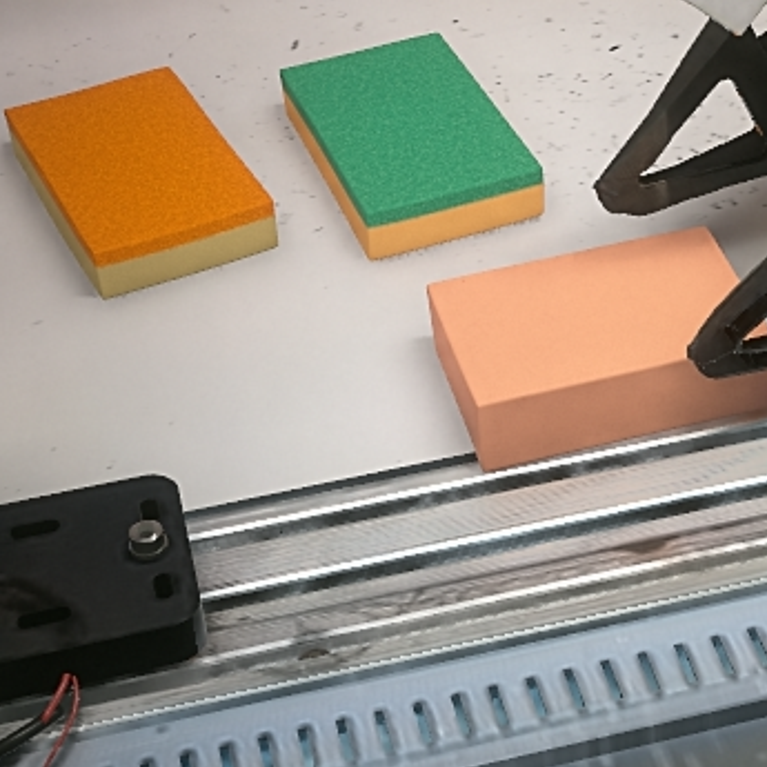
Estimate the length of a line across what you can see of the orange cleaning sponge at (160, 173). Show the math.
Actual span ≈ 7.4 cm
Edges: (44, 207), (235, 153)
Span in the image = sqrt((235 - 44)^2 + (207 - 153)^2) = 198 px
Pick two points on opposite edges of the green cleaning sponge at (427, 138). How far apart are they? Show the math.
Actual span ≈ 7.3 cm
Edges: (318, 168), (504, 117)
Span in the image = sqrt((504 - 318)^2 + (168 - 117)^2) = 193 px
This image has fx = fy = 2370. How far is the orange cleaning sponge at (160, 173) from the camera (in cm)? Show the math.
Depth = focal length * actual span / span in the image = 2370 * 7.4 / 198 = 88.6 cm
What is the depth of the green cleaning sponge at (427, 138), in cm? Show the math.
Depth = focal length * actual span / span in the image = 2370 * 7.3 / 193 = 89.6 cm
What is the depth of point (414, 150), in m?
0.88
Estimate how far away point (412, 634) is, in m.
0.70
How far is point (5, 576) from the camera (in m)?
0.69
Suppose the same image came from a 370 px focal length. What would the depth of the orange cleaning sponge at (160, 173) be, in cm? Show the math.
Depth = focal length * actual span / span in the image = 370 * 7.4 / 198 = 13.8 cm
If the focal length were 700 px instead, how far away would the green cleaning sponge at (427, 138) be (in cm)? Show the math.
Depth = focal length * actual span / span in the image = 700 * 7.3 / 193 = 26.5 cm
